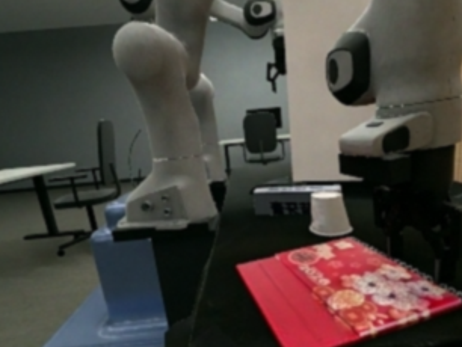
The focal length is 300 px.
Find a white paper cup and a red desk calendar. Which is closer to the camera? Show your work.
White paper cup: pixel (334, 210), depth: about 55.2 cm
Red desk calendar: pixel (302, 299), depth: about 36.0 cm
Depths: 36.0 < 55.2
Closer: red desk calendar
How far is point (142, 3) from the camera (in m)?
0.944
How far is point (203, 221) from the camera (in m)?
0.645
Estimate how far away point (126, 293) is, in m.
0.903
